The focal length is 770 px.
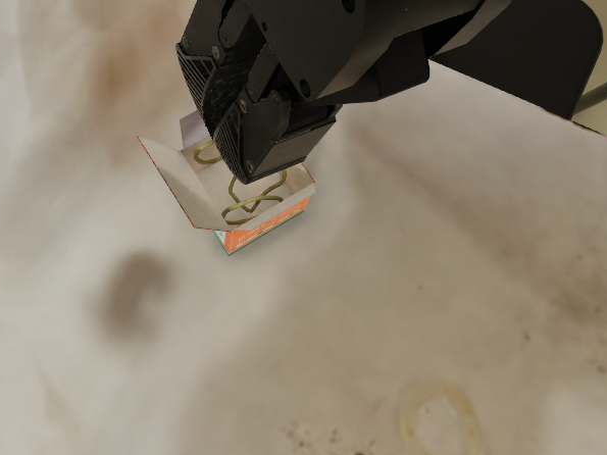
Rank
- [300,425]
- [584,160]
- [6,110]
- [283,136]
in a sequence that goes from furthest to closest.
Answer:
[584,160] → [6,110] → [300,425] → [283,136]

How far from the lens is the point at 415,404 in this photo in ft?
1.312

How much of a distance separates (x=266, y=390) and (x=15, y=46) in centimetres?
23.7

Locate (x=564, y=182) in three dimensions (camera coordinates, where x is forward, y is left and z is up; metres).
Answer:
(0.445, -0.145, 0.026)

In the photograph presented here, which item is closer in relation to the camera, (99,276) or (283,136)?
(283,136)

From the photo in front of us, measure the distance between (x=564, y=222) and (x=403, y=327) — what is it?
0.361 ft

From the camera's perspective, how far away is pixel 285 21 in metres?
0.205

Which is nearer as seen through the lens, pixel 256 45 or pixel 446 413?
pixel 256 45

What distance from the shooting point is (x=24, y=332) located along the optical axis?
0.384m

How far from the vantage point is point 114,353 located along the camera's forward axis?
1.270 feet

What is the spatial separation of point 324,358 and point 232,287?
0.060m

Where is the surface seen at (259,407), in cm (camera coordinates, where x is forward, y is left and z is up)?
(38.9, 2.2, -9.0)

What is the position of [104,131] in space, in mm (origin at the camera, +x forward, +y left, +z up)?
(420, 110, 53)

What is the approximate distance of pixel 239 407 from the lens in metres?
0.388

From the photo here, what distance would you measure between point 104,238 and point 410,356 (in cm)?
17.1

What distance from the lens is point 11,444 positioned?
1.210ft

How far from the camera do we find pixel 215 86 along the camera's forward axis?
0.970 ft

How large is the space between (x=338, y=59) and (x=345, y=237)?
0.234 meters

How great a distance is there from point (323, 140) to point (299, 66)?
227 mm

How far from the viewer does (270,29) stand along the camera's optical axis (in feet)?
0.697

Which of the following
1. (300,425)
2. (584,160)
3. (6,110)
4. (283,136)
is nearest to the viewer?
(283,136)

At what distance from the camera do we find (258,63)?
0.255 meters

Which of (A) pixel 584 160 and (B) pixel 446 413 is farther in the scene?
(A) pixel 584 160
